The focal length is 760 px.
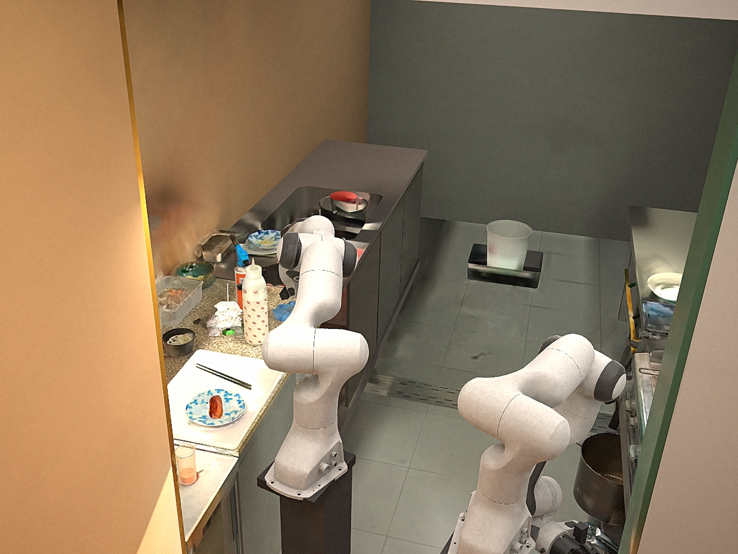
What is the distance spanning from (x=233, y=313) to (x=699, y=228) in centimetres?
167.1

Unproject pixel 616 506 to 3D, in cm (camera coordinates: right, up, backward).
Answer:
(86.7, -80.2, -267.0)

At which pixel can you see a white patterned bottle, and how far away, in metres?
(254, 330), 2.443 metres

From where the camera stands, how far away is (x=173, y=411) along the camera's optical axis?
2124mm

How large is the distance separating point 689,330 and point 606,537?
155.5cm

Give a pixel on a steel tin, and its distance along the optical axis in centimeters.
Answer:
[214,242], 311.1 centimeters

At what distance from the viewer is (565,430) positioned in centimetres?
155.0

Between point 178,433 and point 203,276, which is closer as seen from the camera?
point 178,433

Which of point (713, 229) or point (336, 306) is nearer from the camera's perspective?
point (713, 229)

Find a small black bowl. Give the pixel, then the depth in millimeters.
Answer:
(182,350), 2385 millimeters

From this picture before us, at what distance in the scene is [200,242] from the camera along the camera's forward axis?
299.7 centimetres

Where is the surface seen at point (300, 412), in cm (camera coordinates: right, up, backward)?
(-16.9, -33.4, -187.6)

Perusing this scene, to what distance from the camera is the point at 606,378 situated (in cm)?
178.2

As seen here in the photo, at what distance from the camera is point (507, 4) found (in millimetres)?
938

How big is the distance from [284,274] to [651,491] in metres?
1.534

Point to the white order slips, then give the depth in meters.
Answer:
(225, 313), 2.476 meters

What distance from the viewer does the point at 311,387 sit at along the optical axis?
1861 millimetres

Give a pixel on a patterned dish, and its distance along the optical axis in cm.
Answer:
(263,240), 315.9 cm

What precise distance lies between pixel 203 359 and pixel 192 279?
507 millimetres

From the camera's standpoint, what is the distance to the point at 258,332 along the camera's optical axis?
244.9cm

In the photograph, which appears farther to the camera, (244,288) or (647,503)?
(244,288)

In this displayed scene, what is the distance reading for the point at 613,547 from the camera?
2.393 metres
